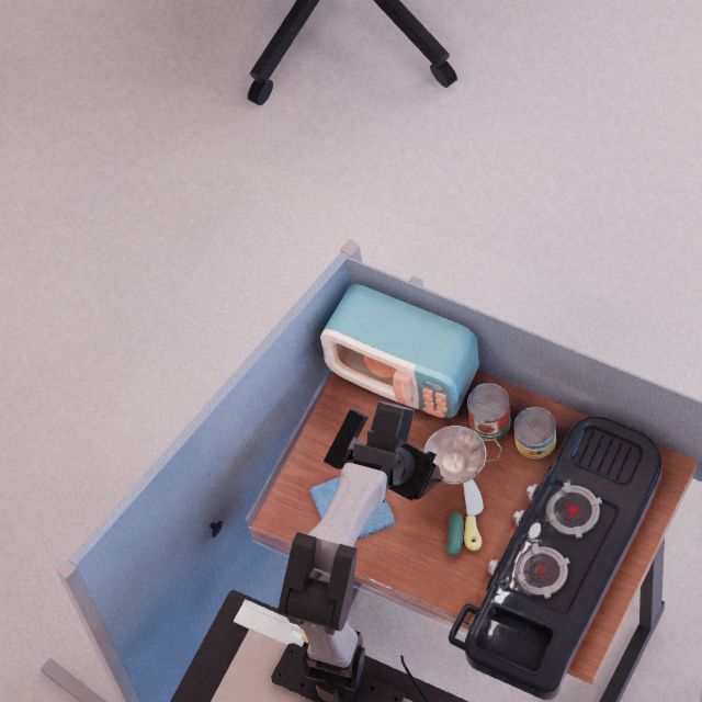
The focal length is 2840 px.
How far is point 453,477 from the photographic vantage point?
4409 mm

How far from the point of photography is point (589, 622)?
4.34 m

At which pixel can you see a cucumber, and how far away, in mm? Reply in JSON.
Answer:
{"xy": [453, 524], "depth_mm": 4430}

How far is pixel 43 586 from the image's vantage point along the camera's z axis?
5.24 metres

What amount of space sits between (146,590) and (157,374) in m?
0.91

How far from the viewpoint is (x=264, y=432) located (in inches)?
180.88

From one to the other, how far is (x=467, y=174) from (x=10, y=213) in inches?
35.52

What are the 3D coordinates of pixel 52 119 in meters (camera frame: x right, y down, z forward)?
(-0.597, -0.463, 5.669)

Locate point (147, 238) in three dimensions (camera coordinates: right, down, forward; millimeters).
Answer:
(-397, -219, 5535)

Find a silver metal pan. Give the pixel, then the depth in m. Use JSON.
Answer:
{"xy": [462, 463], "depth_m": 4.421}

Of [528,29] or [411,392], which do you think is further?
[528,29]

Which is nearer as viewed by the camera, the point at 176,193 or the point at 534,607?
the point at 534,607

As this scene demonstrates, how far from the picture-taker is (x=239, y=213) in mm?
5541

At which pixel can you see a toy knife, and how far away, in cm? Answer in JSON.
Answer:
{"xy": [471, 496], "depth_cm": 446.7}

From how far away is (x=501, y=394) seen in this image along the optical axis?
4.46 m

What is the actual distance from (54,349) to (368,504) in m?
1.52

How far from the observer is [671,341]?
5.35 m

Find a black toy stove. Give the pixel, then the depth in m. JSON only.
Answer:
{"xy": [568, 589], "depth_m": 4.348}

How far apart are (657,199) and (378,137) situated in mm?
562

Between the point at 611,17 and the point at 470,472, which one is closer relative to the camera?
the point at 470,472

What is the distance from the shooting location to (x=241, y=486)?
183.06 inches
